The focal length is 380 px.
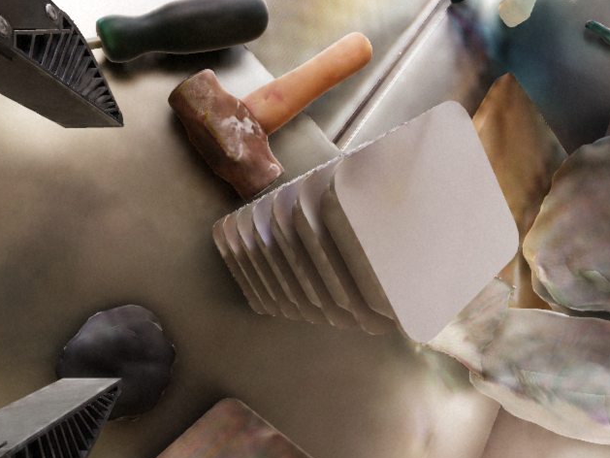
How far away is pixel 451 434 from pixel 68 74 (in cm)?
37.0

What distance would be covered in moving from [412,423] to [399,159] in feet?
0.860

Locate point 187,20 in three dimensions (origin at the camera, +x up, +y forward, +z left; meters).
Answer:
(0.121, 0.224, 0.069)

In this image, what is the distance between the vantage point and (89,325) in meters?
0.190

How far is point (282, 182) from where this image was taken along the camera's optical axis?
0.275 meters

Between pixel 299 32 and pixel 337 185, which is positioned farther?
pixel 299 32

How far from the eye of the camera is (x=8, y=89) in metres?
0.122

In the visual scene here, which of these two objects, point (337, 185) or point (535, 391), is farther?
point (535, 391)

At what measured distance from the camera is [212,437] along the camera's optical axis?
0.634ft

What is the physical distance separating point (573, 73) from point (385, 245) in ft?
1.753

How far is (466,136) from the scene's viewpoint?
0.148 meters

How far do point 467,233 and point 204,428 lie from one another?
0.173 metres

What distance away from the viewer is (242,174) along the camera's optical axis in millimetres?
231

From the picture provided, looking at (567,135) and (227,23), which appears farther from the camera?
(567,135)

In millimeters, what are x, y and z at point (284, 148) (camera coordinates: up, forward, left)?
(58, 280, 16)

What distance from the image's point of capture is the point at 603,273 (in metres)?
0.288

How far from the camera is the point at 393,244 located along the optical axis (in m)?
0.123

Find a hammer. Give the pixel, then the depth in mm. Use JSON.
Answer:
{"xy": [218, 121], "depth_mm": 221}
